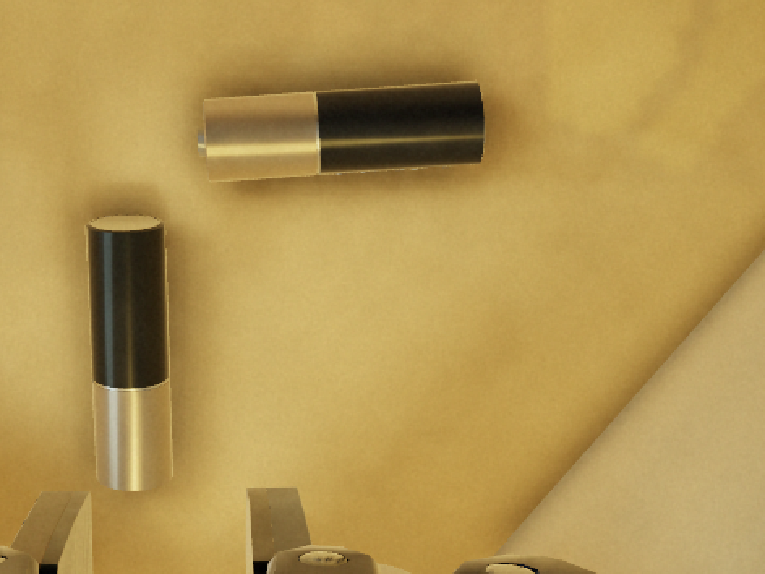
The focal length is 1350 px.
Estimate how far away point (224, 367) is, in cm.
25.8
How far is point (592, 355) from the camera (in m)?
0.258
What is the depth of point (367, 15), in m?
0.243
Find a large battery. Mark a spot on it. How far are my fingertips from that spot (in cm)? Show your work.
Where the fingertips would meet: pixel (170, 560), depth ≈ 18.7 cm
Large battery: pixel (120, 383), depth ≈ 24.3 cm
Forward = object depth - fingertip depth = 24.3 - 18.7 = 5.6 cm
Right of the fingertips ≈ -1.1 cm
Down from the fingertips ≈ -2.2 cm
Distance = sqrt(forward^2 + right^2 + down^2) = sqrt(5.6^2 + (-1.1)^2 + (-2.2)^2) = 6.1 cm
